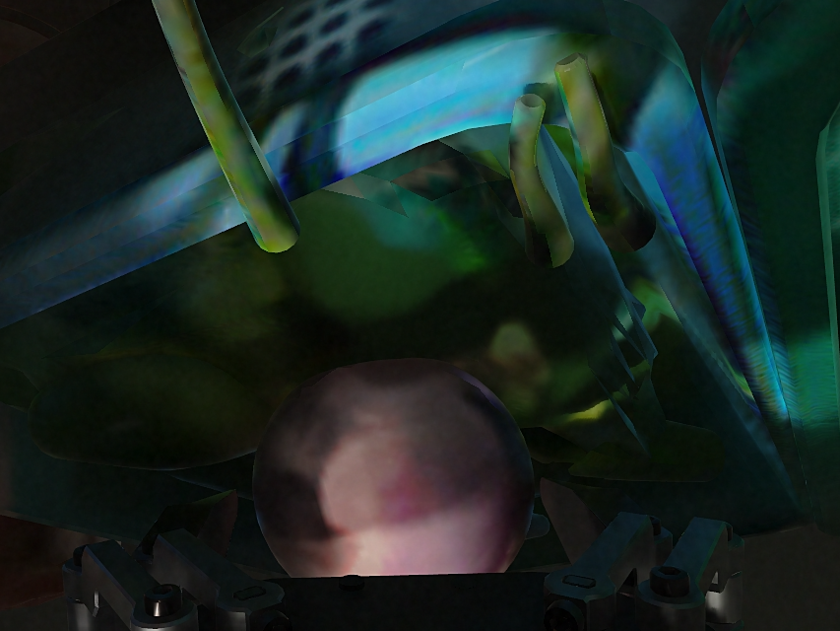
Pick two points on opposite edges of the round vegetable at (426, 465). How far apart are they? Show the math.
True size ~ 7.3 cm
Opposite edges: (253, 470), (531, 463)
Apparent size = sqrt((531 - 253)**2 + (470 - 463)**2) = 278 px
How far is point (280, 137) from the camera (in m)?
0.12
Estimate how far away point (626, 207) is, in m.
0.13
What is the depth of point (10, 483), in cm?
27.5
